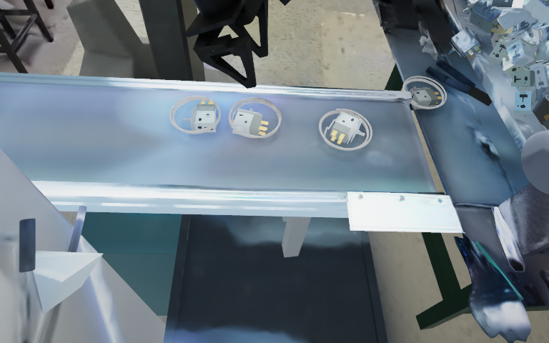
distance from camera to the boxy electrical component near 343,130	55.5 cm
closest to lens, the spot at pixel 254,116 or the spot at pixel 392,224	the spot at pixel 392,224
d(the spot at pixel 171,38, the boxy electrical component near 343,130)	68.8 cm
deeper of the spot at pixel 286,289 and the spot at pixel 365,189	the spot at pixel 286,289
deeper of the spot at pixel 525,271 and the spot at pixel 171,38	the spot at pixel 171,38
